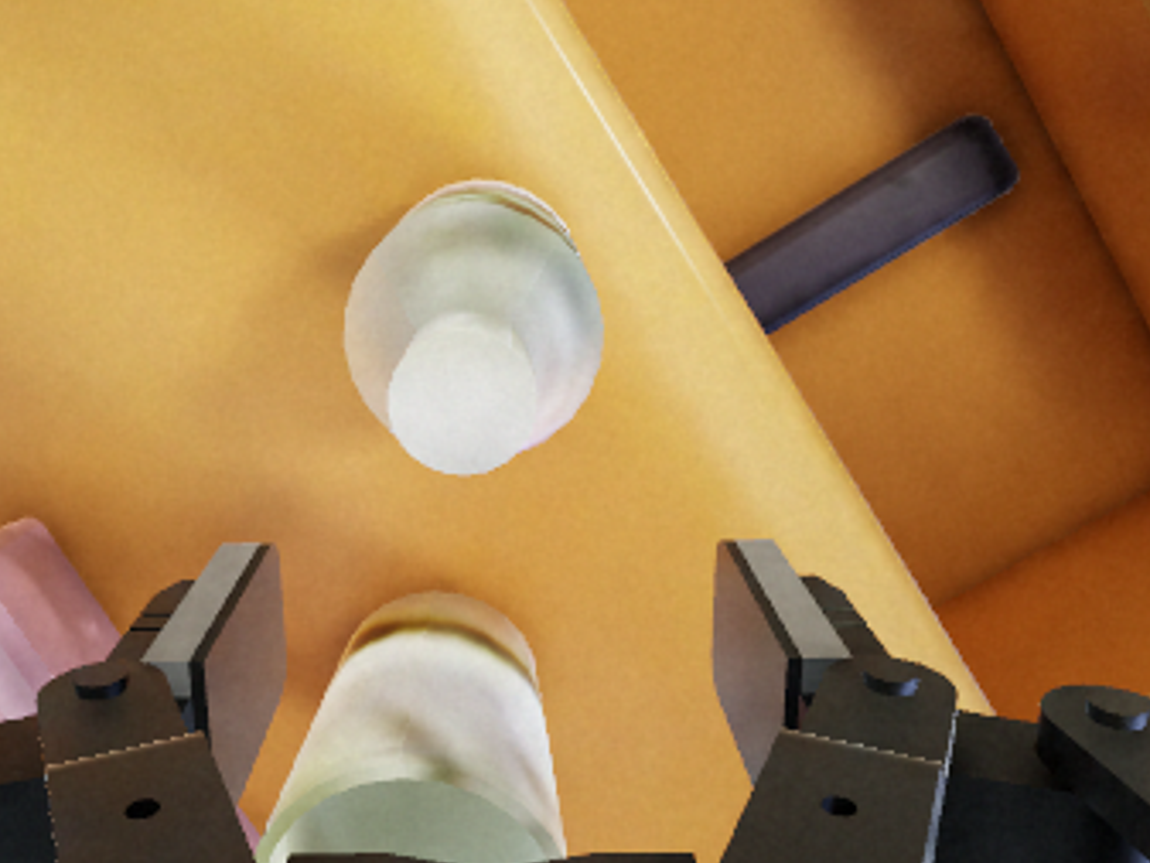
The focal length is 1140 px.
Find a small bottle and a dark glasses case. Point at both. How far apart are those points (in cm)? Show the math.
Small bottle: at (489, 312), depth ≈ 21.0 cm
Dark glasses case: at (940, 182), depth ≈ 48.8 cm
Difference in the image plane ≈ 21.2 cm
Depth difference = 48.8 − 21.0 = 27.8 cm
Distance = √(difference in the image plane² + depth difference²) = √(21.2² + 27.8²) = 35.0 cm
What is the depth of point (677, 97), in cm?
49.9
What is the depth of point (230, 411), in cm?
35.0
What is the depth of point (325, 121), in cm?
32.5
